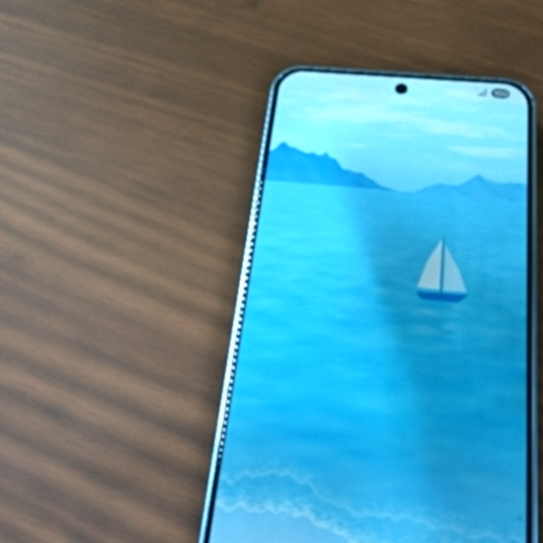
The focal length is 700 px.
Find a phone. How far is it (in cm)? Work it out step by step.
Position in the image: (404, 371)
Endpoints: (236, 309), (536, 309)
Span in pixels = 536 - 236 = 300 px
Physical span ≈ 7.1 cm
Depth = focal length * physical span / span in pixels = 700 * 7.1 / 300 = 16.6 cm
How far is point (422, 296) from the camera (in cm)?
16.7
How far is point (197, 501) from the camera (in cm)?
16.1
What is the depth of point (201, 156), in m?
0.19
